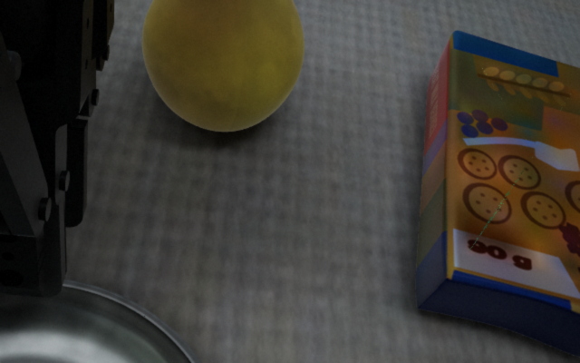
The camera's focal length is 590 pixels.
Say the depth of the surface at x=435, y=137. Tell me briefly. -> Maybe 28.2cm.
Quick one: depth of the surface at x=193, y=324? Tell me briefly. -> 21.9cm or so.
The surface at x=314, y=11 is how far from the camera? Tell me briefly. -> Somewhere near 35.6cm.
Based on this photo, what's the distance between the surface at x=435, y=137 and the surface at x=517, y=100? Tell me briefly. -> Estimated: 4.6cm.
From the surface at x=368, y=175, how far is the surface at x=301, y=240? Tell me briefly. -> ~5.3cm
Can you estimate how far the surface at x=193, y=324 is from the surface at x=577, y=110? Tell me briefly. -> Straight line: 21.3cm.
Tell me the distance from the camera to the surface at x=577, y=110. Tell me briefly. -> Close to 29.3cm.
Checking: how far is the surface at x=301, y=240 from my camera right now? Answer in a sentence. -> It's 25.3cm away.
